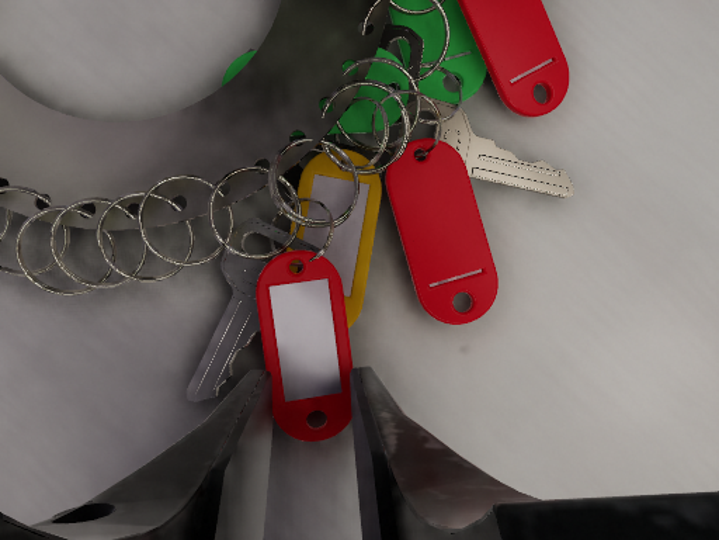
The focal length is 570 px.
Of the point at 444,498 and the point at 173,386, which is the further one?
the point at 173,386

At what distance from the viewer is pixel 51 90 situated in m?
0.157

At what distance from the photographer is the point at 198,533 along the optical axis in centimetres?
7.9

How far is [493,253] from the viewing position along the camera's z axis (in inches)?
6.21

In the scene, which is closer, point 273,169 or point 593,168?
point 273,169

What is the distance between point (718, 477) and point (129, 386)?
16.0cm

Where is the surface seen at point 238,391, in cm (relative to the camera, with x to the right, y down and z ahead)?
(-2.6, 2.6, 12.5)

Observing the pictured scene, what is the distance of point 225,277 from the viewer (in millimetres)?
155

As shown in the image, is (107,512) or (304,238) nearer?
(107,512)

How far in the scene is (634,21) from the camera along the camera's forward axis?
16.3cm

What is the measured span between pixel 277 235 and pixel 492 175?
5.9 cm

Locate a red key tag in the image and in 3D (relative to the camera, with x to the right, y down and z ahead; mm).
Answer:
(455, 249), at (25, -5, 149)

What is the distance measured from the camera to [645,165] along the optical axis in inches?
6.33

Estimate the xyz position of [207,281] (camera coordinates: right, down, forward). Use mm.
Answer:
(-41, 3, 155)

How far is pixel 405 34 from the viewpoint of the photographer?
15.2 cm

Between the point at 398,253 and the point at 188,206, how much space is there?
5.6 centimetres

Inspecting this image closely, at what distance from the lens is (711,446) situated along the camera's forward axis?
0.156 metres

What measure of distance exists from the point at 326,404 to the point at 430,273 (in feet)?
0.141
